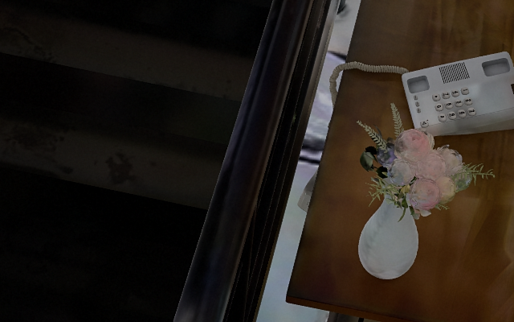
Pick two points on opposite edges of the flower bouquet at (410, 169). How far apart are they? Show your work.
True size ≈ 14.2 cm
Edges: (387, 204), (433, 137)
Size in pixels = √((433 - 387)² + (204 - 137)²) = 81 px
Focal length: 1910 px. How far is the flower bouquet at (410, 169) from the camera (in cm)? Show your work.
Depth = focal length × true size / size in pixels = 1910 × 14.2 / 81 = 334.8 cm
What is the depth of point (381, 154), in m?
3.191
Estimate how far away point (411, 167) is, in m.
3.152
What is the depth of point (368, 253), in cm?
331.6
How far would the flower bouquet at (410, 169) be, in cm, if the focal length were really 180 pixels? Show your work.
Depth = focal length × true size / size in pixels = 180 × 14.2 / 81 = 31.6 cm
